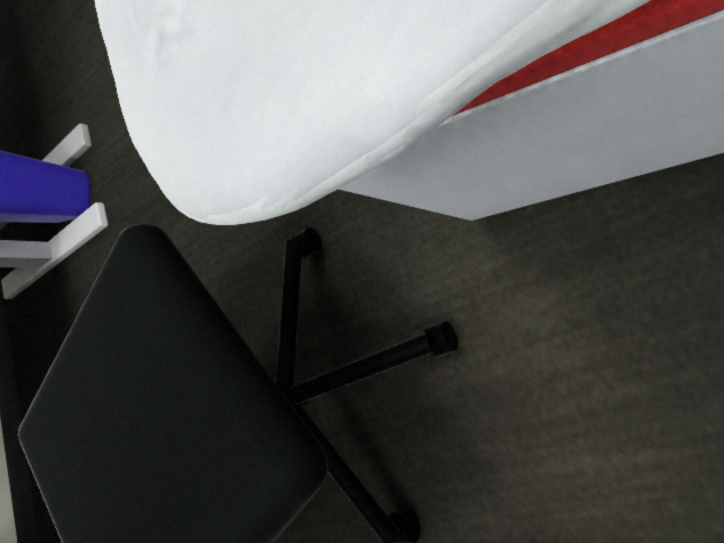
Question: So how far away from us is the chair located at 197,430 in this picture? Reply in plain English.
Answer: Estimated at 615 mm.

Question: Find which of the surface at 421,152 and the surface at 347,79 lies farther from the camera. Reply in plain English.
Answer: The surface at 421,152 is deeper.

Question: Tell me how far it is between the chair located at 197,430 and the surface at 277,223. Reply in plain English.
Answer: roughly 628 mm

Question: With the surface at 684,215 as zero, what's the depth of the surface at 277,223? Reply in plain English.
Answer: The surface at 277,223 sits 445 mm further back.

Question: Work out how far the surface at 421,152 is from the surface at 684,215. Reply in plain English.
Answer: Straight line: 500 mm.

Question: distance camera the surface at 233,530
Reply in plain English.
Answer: Somewhere near 581 mm.

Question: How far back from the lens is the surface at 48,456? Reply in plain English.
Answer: Depth: 806 mm.

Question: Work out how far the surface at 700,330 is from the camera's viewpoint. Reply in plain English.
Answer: 711 mm from the camera.

